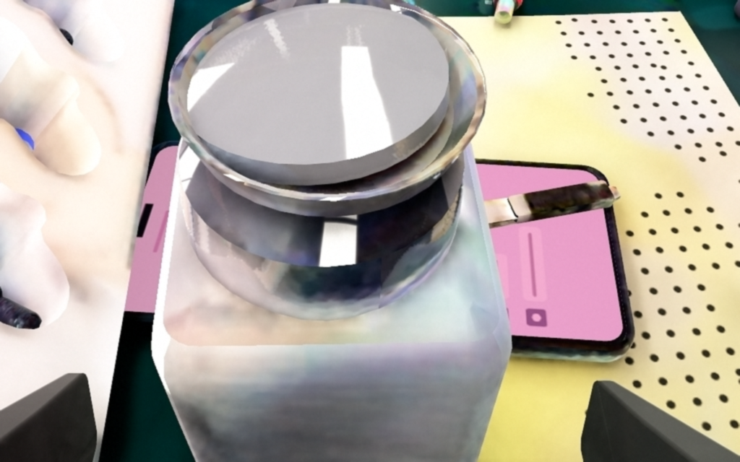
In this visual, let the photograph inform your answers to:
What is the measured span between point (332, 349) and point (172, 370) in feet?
0.077

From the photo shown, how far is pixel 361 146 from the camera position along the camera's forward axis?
0.092 m

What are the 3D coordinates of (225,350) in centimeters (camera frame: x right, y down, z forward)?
(-2.0, 1.7, 10.5)

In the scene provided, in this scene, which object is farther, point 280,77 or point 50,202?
point 50,202

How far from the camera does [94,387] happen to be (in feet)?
0.570

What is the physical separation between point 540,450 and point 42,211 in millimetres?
148

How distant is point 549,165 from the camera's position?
0.860 feet

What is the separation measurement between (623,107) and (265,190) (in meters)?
0.243

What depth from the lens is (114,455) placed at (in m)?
0.201

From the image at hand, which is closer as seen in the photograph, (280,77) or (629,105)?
(280,77)

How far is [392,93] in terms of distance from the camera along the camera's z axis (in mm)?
98

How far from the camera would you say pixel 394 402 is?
4.49 inches

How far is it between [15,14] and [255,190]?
172mm

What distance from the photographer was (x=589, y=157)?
0.278 meters

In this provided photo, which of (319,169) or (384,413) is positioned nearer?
(319,169)

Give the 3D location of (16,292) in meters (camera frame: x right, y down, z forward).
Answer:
(-0.094, 0.016, 0.197)

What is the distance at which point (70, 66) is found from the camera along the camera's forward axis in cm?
22.3
